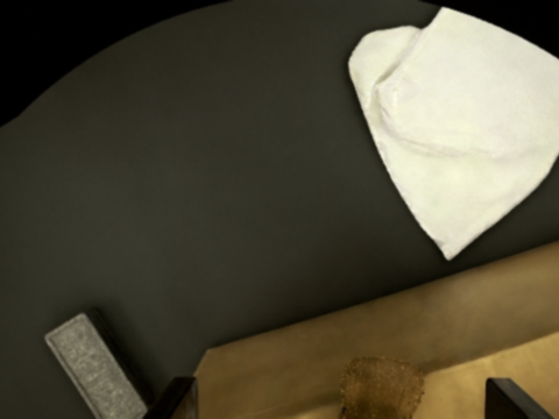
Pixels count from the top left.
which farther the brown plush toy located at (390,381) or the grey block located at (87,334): The grey block.
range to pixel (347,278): 61 centimeters.
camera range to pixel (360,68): 58 centimeters.
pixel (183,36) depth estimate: 61 centimeters.
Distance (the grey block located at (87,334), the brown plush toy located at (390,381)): 37 centimeters.
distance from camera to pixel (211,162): 61 centimeters.
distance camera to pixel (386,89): 56 centimeters.
